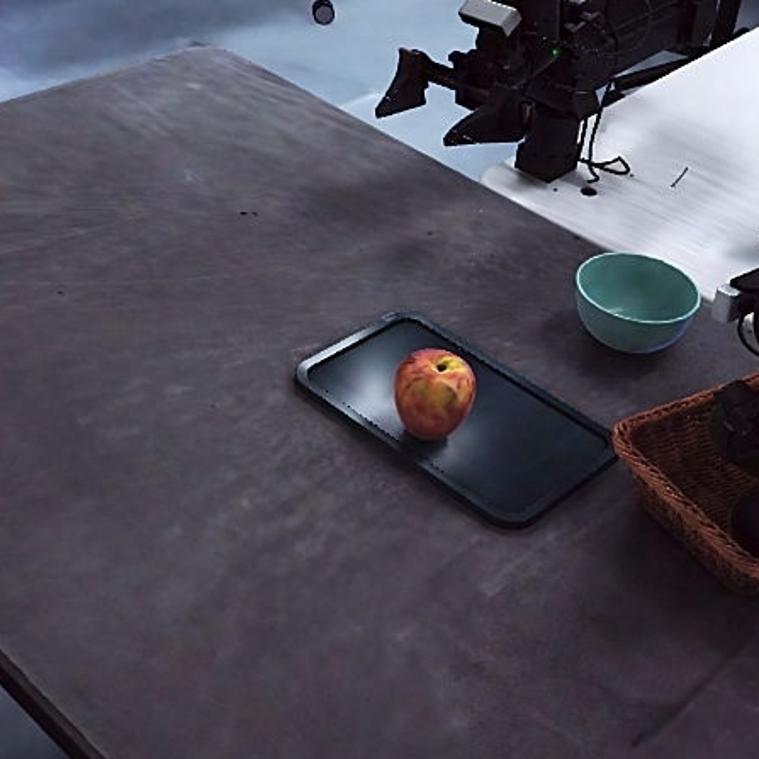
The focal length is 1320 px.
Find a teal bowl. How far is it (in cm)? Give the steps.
Pixel: (663, 299)
Endpoints: (577, 303), (699, 303)
Size in the image = 699 - 577 = 122 px
Physical size ≈ 11.8 cm
Depth = focal length × physical size / size in the image = 1320 × 11.8 / 122 = 127.7 cm
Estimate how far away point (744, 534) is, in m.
1.013
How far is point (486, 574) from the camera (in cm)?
101.8
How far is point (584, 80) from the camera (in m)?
1.443
